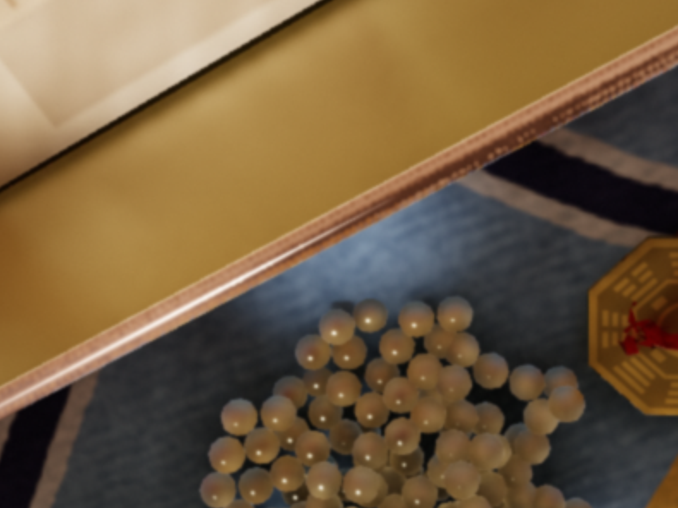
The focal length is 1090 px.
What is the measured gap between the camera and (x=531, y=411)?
0.434 feet

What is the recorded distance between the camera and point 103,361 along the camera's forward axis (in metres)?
0.078

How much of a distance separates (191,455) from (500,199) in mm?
52

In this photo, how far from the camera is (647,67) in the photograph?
6.7 cm

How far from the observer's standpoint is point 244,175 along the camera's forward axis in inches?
3.50

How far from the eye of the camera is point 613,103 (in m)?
0.119

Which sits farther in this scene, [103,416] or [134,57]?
[103,416]

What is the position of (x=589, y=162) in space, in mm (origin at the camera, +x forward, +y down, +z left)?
(122, -10, -28)

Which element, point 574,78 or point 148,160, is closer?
point 574,78

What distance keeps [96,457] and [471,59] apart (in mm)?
85

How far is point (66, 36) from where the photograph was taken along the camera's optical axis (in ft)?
0.375

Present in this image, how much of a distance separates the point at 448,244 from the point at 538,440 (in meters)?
0.026

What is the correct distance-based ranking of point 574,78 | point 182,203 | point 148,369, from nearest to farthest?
point 574,78 → point 182,203 → point 148,369

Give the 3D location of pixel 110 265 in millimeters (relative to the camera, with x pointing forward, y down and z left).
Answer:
(90, 1, 19)

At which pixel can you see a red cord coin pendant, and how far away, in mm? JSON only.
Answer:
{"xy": [671, 308], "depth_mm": 130}

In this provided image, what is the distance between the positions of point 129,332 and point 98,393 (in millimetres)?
65

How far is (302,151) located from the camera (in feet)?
0.283

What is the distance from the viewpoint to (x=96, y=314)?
0.083 meters
